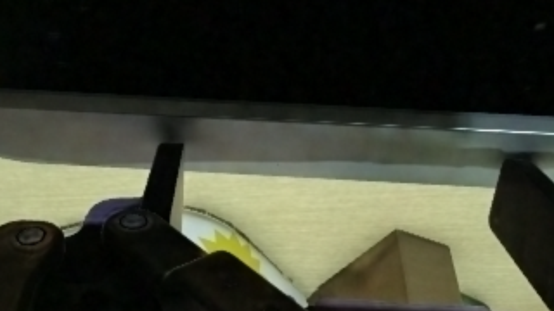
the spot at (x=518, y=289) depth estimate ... 48.9 cm
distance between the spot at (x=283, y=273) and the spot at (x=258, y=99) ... 21.4 cm
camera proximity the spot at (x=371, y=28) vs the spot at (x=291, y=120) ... the spot at (x=291, y=120)
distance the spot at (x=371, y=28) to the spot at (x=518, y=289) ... 31.6 cm
